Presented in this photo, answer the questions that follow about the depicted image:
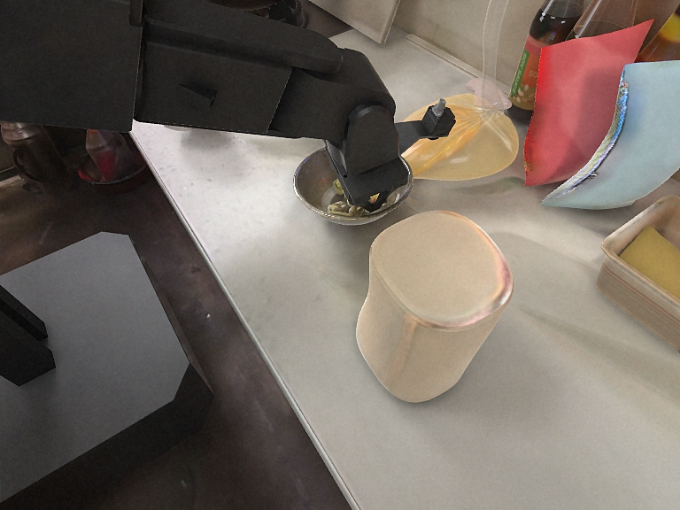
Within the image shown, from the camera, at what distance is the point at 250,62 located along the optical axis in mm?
294

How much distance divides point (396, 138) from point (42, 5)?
11.01 inches

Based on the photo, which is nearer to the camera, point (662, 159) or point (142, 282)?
point (662, 159)

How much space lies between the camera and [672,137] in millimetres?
435

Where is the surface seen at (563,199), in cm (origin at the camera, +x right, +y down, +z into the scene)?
(27.9, -6.9, 53.2)

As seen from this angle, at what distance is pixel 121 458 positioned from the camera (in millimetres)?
961

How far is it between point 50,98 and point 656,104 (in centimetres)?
50.5

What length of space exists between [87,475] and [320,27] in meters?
1.079

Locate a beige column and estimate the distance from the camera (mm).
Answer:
[392, 340], 338 mm

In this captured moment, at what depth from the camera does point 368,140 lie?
0.393 metres

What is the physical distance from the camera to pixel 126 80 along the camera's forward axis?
0.842 ft

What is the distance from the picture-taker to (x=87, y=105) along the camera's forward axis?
26.0 centimetres

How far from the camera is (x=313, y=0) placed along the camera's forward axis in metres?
0.957

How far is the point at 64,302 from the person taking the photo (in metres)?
1.098

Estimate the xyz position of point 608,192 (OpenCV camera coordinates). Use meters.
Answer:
(0.314, -0.073, 0.497)

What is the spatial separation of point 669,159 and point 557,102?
0.429 ft

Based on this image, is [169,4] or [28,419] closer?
[169,4]

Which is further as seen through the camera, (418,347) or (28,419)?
(28,419)
